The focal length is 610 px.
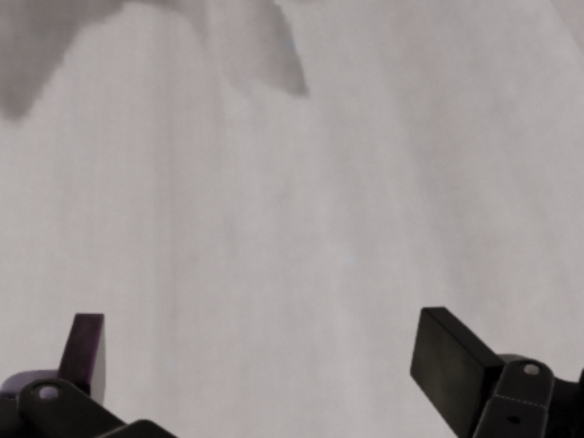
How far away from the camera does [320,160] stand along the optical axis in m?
0.296

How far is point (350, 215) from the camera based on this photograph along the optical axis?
285 mm

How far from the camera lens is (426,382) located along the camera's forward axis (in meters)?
0.159

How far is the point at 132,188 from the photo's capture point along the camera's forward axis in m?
0.370

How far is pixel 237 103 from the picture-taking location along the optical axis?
344 mm

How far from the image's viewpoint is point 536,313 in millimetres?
332

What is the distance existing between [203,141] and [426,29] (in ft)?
0.655

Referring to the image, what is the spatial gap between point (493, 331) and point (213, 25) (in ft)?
0.855

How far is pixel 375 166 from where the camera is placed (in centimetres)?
31.5

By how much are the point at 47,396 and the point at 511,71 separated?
35.5 centimetres

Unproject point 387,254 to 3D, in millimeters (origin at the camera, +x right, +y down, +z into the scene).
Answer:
(45, 17, 285)

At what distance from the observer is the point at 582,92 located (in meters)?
0.336

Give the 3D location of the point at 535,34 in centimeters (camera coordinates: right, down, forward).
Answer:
(16.1, -11.3, 36.3)

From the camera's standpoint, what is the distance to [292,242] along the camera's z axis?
28.3 centimetres

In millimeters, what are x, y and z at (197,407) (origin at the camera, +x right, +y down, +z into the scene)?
(-46, 97, 303)
